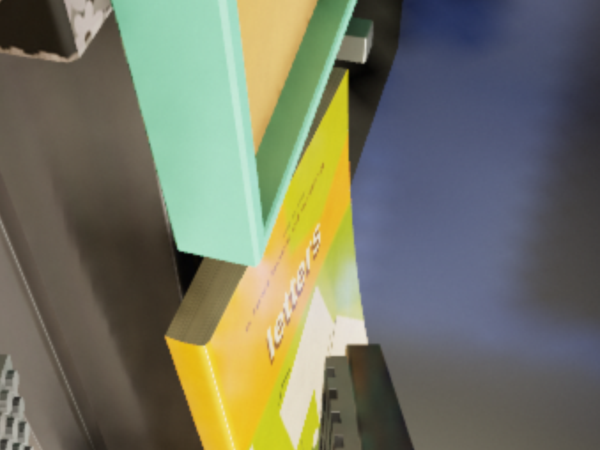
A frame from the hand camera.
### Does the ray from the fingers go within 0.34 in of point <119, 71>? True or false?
false

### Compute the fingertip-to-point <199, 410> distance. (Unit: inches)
4.2 in

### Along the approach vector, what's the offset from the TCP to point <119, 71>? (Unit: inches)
3.7 in

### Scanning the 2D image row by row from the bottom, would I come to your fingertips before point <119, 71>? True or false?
true

